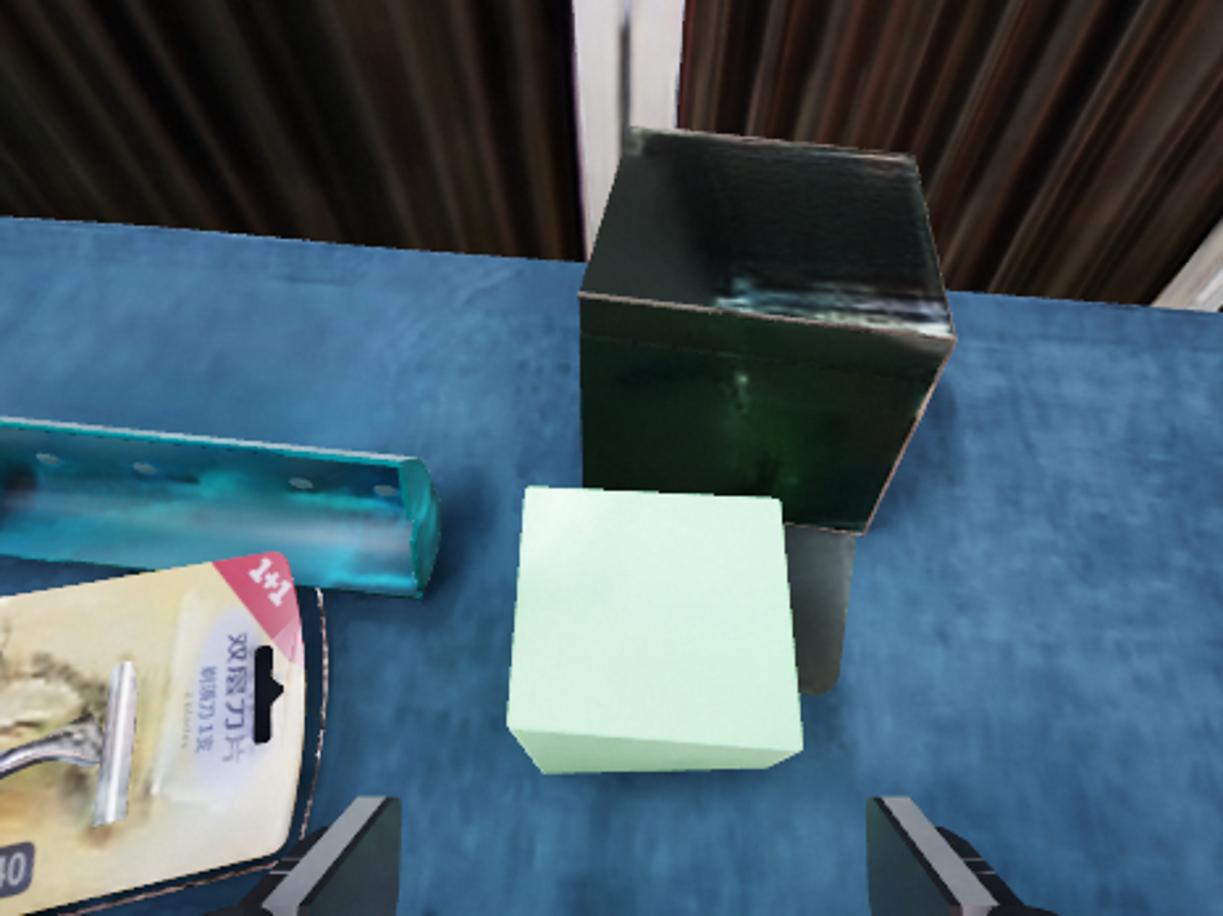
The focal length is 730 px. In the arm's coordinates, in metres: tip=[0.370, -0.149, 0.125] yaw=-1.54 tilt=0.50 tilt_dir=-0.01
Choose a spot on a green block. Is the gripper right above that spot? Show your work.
Green block: pixel (688, 628)
Going straight down, the gripper lands at: (630, 859)
Gap right in the picture ≈ 0.013 m
Gap up in the picture ≈ 0.045 m
Picture right, in the arm's axes = (cos(yaw), sin(yaw)) = (cos(-1.54), sin(-1.54)) = (0.031, -1.000)
Picture up, in the arm's axes = (-sin(yaw), cos(yaw)) = (1.000, 0.031)
Move = gap right × picture right + gap up × picture up = 0.013 × (0.031, -1.000) + 0.045 × (1.000, 0.031) = (0.045, -0.012) m
Target = tip + move = (0.370, -0.149) + (0.045, -0.012) = (0.415, -0.161) m
Distance to move = √(0.045² + (-0.012)²) = 0.047 m
Lined up (within 0.02 m)? 0.047 ≥ 0.02, so no
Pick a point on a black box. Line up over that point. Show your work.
Black box: pixel (741, 248)
Going straight down, the gripper lands at: (630, 859)
Gap right in the picture ≈ 0.032 m
Gap up in the picture ≈ 0.157 m
Picture right, in the arm's axes = (cos(yaw), sin(yaw)) = (cos(-1.54), sin(-1.54)) = (0.031, -1.000)
Picture up, in the arm's axes = (-sin(yaw), cos(yaw)) = (1.000, 0.031)
Move = gap right × picture right + gap up × picture up = 0.032 × (0.031, -1.000) + 0.157 × (1.000, 0.031) = (0.158, -0.027) m
Target = tip + move = (0.370, -0.149) + (0.158, -0.027) = (0.528, -0.176) m
Distance to move = √(0.158² + (-0.027)²) = 0.160 m
Lined up already (within 0.02 m)? 0.160 ≥ 0.02, so no
